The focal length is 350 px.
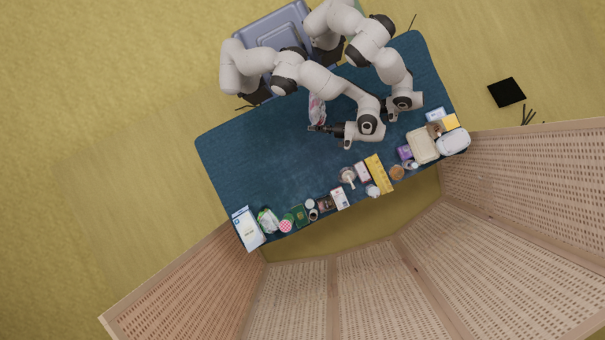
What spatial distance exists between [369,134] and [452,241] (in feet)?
2.96

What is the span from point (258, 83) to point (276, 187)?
594mm

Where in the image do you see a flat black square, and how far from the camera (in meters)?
(502, 97), 2.545 meters

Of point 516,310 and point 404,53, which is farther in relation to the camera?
point 404,53

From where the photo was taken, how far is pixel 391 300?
5.643 feet

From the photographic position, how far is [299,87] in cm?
195.0

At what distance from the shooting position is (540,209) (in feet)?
4.68

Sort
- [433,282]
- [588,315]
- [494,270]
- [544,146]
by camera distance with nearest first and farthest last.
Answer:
[588,315] → [544,146] → [494,270] → [433,282]

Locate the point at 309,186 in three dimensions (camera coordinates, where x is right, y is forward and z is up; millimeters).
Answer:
(38, 1981, -92)

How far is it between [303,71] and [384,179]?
0.85 m

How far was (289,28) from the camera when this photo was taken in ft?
6.28

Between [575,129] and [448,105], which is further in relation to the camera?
[448,105]

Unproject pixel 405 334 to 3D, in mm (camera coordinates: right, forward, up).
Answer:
(415, 1410, -664)

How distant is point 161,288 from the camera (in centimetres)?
138.7

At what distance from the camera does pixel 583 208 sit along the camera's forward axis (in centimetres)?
117.7

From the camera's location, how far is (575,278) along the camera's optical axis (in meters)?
1.17

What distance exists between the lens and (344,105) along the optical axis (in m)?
1.94

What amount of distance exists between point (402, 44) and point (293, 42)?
594 mm
